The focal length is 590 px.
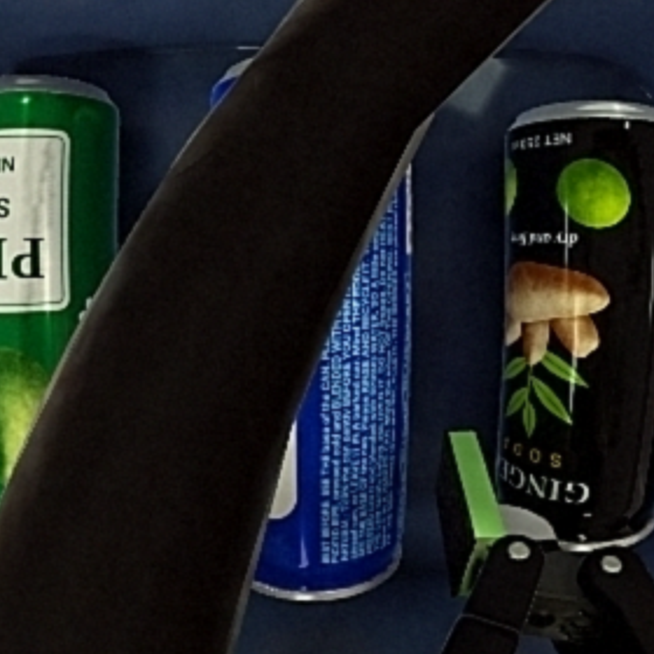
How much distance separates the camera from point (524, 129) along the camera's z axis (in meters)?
0.140

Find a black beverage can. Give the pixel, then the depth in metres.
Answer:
[566, 197], 0.132 metres

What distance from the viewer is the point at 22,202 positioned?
4.95 inches

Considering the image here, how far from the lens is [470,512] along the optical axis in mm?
122

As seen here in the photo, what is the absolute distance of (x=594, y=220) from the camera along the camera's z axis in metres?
0.129

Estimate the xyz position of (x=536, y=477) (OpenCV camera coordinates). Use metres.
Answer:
(0.055, 0.040, 0.146)

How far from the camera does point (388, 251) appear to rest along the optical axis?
13.4 centimetres

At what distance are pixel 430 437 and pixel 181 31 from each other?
148 millimetres

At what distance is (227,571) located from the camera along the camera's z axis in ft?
0.081

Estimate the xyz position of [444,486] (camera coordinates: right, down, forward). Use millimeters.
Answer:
(30, 41, 144)

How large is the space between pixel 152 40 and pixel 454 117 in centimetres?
9.7

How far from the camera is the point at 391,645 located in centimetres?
15.9

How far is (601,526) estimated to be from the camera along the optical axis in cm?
13.9

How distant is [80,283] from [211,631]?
131 millimetres

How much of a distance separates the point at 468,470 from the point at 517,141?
84mm

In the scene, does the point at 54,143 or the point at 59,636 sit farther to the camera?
the point at 54,143
